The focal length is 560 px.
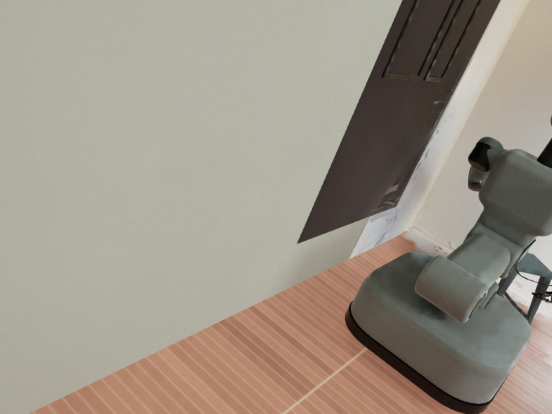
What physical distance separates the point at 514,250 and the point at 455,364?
1.758 feet

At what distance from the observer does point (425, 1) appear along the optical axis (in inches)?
72.99

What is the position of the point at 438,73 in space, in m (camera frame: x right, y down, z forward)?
(0.659, -0.542, 2.292)

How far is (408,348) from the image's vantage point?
1.909 metres

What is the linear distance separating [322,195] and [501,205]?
67.1 centimetres

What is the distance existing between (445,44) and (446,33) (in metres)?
0.073

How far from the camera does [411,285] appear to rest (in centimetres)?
205.5

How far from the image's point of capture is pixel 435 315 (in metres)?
1.929

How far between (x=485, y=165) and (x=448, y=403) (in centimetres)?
89.3

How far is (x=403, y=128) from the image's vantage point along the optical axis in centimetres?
232.0

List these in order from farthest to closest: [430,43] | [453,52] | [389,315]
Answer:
[453,52], [430,43], [389,315]

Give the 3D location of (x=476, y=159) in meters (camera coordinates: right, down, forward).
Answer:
(0.768, -0.181, 2.166)

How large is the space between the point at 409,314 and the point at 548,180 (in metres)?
0.689

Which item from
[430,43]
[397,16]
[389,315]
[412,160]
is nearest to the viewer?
[397,16]

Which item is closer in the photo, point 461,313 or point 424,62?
point 461,313

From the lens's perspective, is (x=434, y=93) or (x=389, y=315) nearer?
(x=389, y=315)

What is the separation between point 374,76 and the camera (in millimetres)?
1856

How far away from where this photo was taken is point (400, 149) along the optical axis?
7.981 feet

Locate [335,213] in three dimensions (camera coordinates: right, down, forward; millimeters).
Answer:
(236, 27, 2241)

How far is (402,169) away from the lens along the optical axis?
8.506ft

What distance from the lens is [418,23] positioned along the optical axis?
1.902 m

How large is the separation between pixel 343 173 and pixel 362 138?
0.146m

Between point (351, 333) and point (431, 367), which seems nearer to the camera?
point (431, 367)
